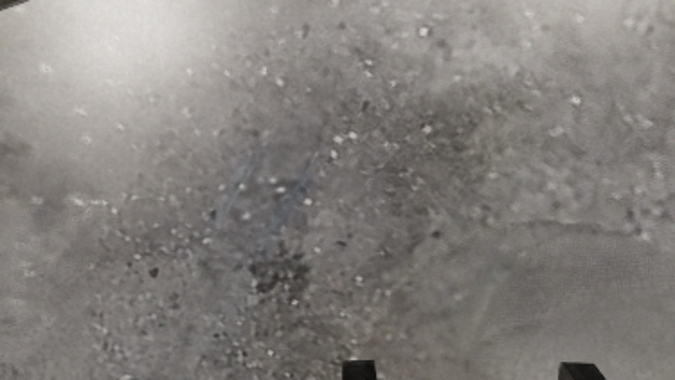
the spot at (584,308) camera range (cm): 28
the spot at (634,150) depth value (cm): 27
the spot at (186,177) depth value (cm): 28
